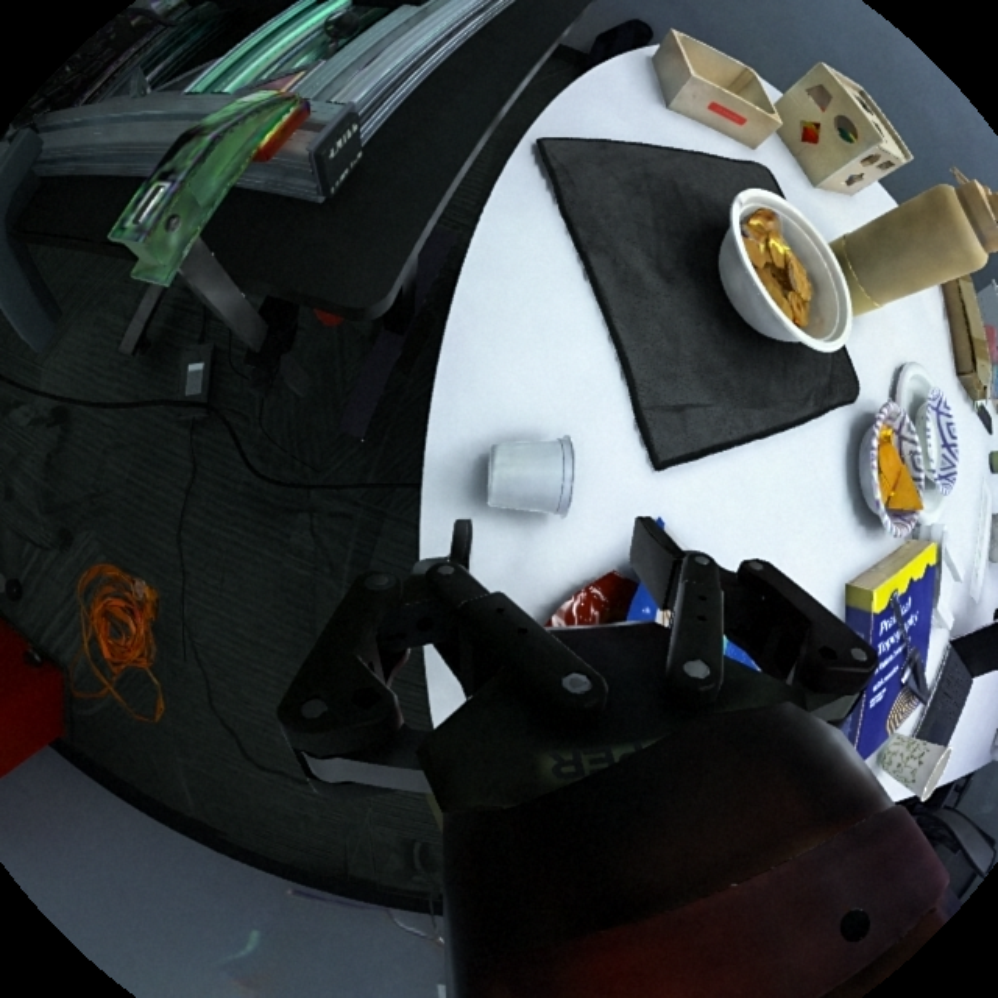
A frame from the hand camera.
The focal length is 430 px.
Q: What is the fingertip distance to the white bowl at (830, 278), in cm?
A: 38.0 cm
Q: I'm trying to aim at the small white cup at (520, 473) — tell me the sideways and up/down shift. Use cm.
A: Left: 0.7 cm, then up: 0.5 cm
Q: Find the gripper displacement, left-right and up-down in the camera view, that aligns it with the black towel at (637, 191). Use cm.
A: Right: 11.1 cm, then up: 22.3 cm
